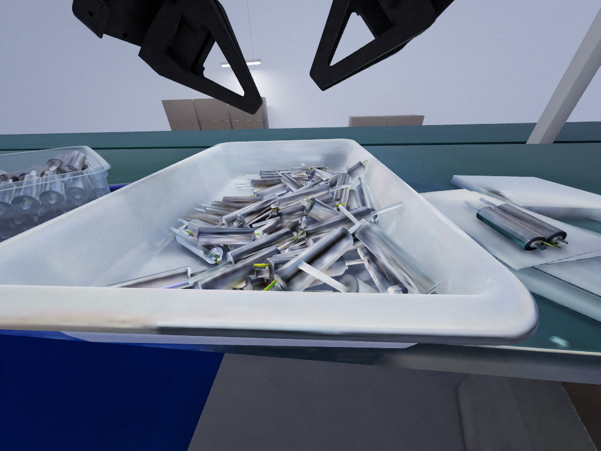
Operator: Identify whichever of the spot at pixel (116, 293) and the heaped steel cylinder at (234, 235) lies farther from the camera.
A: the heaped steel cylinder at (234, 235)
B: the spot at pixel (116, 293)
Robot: A
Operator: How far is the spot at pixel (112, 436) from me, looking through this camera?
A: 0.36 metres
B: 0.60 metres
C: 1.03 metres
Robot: B
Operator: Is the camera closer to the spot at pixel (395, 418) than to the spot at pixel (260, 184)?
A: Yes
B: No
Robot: B
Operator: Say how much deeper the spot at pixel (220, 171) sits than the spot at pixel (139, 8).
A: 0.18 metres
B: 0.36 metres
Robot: A
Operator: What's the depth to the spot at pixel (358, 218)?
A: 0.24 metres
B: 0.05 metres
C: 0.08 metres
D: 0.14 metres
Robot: D
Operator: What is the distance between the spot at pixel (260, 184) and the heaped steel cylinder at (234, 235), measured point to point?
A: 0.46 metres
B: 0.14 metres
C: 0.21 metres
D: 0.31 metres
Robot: B
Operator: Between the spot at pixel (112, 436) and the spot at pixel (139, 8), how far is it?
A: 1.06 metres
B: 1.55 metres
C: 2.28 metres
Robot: A
